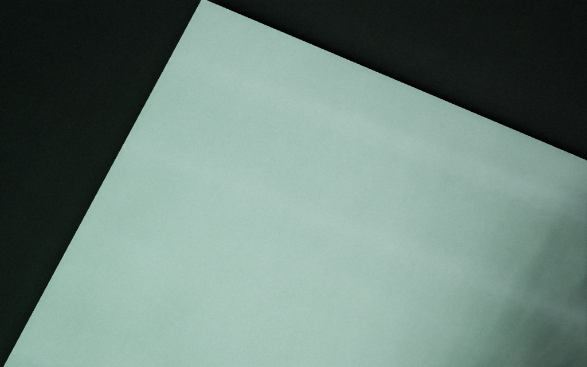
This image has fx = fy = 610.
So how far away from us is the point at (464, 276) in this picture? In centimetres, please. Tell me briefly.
The point at (464, 276) has a depth from the camera of 18.7 centimetres.
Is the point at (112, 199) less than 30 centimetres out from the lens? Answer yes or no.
Yes.
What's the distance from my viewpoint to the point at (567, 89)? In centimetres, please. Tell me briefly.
In camera coordinates, the point at (567, 89) has a depth of 20.8 centimetres.
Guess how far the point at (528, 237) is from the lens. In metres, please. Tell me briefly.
Relative to the camera, the point at (528, 237) sits at a depth of 0.190 metres.
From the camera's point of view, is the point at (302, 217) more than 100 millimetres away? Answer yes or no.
Yes.
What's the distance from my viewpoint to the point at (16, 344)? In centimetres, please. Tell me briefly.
The point at (16, 344) appears at a camera distance of 18.3 centimetres.
